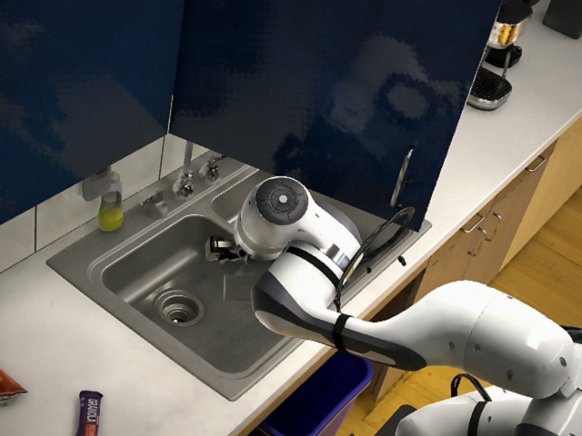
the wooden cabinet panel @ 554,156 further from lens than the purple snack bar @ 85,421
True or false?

True

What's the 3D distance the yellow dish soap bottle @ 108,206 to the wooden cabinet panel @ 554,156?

1.75 m

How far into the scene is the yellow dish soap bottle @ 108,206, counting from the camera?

2.19 m

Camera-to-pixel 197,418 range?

1.89 m

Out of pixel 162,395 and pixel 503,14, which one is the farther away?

Pixel 503,14

